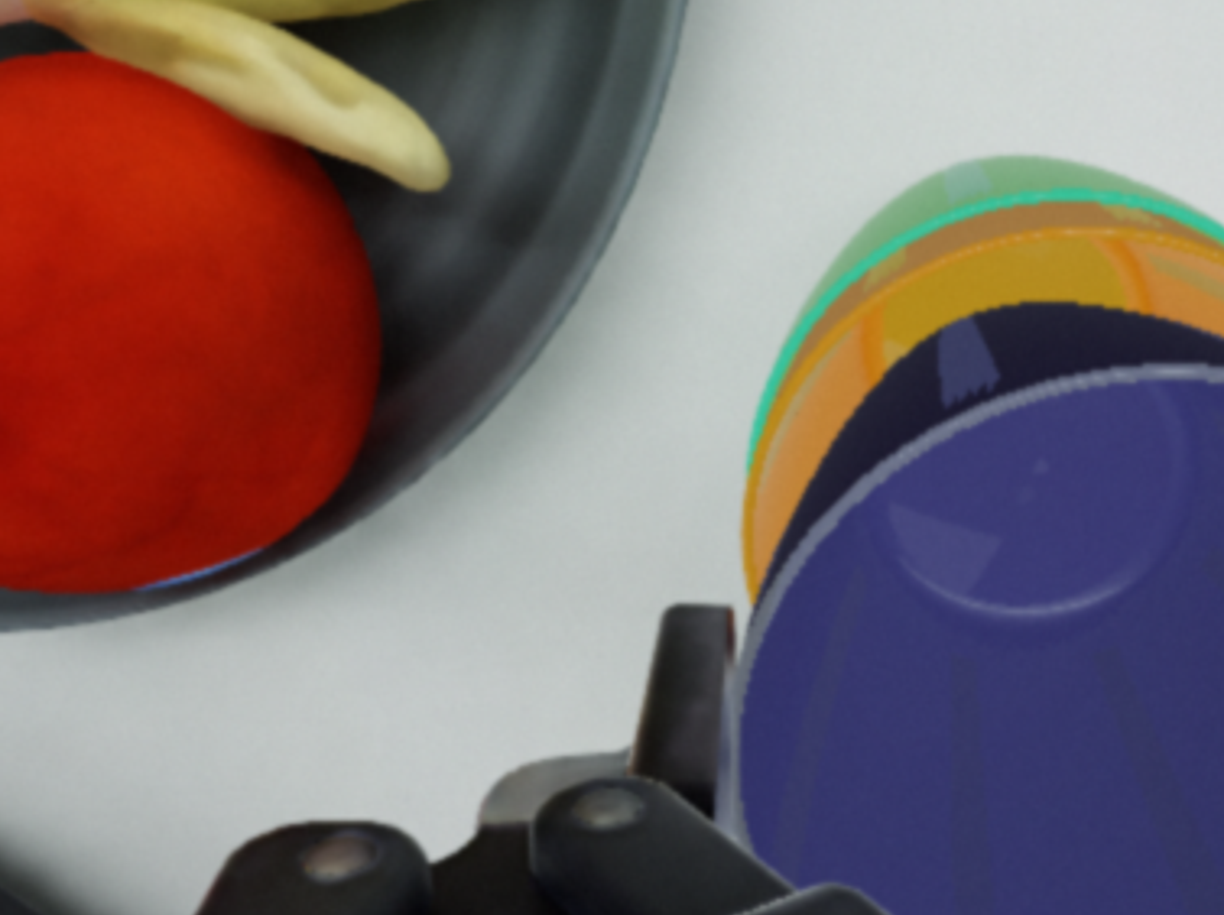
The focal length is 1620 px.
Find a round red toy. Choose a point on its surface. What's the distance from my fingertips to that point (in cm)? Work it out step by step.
Where the fingertips would meet: pixel (1095, 651), depth ≈ 17.4 cm
Round red toy: pixel (92, 420), depth ≈ 20.3 cm
Ahead = object depth − fingertip depth = 20.3 − 17.4 = 2.9 cm
Right of the fingertips ≈ -12.1 cm
Down from the fingertips ≈ -2.7 cm
Distance = √(ahead² + right² + down²) = √(2.9² + (-12.1)² + (-2.7)²) = 12.7 cm
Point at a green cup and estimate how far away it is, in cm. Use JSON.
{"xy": [1001, 173], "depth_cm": 20.7}
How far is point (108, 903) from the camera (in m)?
0.333
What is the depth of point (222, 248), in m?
0.211
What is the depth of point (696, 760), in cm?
13.0
